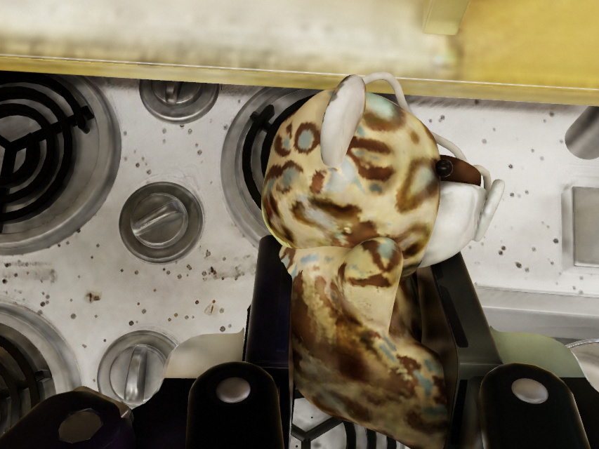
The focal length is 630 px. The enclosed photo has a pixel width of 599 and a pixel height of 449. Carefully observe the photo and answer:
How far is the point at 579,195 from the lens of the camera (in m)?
0.387

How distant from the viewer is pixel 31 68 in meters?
0.172

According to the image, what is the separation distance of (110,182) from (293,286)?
1.078ft

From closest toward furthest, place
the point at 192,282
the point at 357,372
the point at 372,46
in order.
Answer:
the point at 357,372
the point at 372,46
the point at 192,282

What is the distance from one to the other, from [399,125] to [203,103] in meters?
0.334

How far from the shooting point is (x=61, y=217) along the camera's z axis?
1.308ft

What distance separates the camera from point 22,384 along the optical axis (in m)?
0.372

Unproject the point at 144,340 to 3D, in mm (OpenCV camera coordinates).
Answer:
(-94, 71, 385)

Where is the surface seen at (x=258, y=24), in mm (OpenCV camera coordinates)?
(-11, -53, 167)

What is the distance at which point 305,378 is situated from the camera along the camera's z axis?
0.356 ft

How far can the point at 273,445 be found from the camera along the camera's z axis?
75mm

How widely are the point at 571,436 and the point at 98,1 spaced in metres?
0.154

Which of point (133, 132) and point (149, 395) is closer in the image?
point (149, 395)

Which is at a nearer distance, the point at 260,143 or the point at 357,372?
the point at 357,372

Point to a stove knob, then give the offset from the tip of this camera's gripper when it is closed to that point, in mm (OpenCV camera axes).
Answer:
(161, 230), offset (-97, -7, 266)

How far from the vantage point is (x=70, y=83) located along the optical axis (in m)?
0.419

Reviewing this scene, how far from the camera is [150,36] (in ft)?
0.547

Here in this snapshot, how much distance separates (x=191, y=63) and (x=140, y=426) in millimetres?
106
